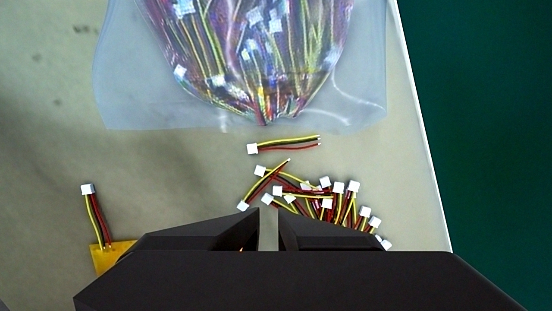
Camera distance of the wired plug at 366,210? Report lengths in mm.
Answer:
148 mm
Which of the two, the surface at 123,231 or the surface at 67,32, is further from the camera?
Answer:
the surface at 123,231
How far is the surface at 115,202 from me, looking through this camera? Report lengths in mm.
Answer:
147 mm
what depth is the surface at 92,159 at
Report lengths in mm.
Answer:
140 mm
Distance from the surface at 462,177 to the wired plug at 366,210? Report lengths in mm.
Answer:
82 mm
